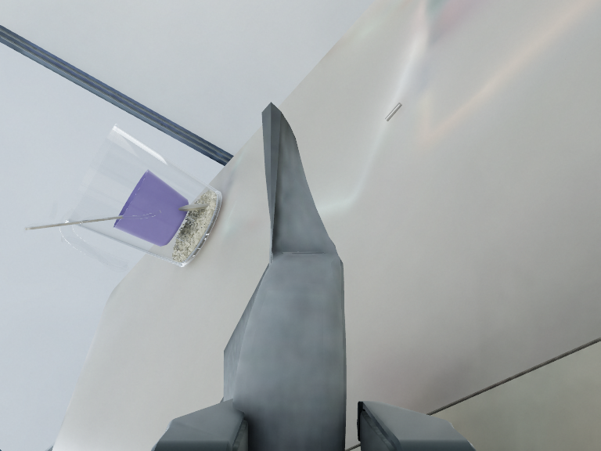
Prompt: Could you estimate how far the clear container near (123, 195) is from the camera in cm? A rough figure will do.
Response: 65 cm

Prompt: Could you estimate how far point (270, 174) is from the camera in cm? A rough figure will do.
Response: 11 cm

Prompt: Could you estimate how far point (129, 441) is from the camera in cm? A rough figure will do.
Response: 60 cm

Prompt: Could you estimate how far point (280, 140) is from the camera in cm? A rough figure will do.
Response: 11 cm

